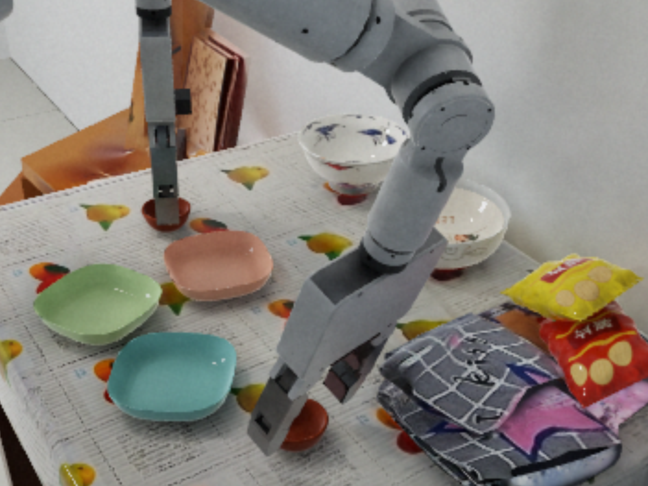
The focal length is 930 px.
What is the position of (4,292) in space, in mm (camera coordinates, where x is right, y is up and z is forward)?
(-437, -69, 1300)

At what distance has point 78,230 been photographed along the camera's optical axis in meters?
1.440

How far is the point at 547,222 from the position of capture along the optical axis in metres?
1.376

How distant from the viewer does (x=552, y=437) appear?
3.291 ft

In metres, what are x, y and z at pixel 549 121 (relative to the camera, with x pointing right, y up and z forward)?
(0.320, 0.173, 1.315)

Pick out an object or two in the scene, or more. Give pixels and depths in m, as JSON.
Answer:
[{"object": "teal square plate", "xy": [196, 383], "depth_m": 1.137}, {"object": "red chip bag", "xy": [595, 352], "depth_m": 1.085}, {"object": "pink square plate", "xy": [246, 254], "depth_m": 1.377}, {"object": "green square plate", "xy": [122, 307], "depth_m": 1.267}, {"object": "yellow chip bag", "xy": [600, 281], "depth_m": 1.126}]

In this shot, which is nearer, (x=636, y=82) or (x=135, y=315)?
(x=636, y=82)

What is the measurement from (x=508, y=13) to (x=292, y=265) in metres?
0.474

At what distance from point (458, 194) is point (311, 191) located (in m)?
0.255

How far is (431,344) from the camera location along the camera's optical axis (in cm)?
113.9

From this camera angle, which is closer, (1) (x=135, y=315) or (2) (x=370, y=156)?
(1) (x=135, y=315)

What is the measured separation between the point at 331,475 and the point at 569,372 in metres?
0.308

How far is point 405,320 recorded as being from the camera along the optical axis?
125.3cm

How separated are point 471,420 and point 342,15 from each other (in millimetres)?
563

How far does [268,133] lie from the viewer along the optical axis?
6.900ft

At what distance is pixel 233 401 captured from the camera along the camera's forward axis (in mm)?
1115

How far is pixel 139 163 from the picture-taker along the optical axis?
6.673 feet

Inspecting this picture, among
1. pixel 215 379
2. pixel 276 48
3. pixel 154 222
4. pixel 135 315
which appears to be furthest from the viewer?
pixel 276 48
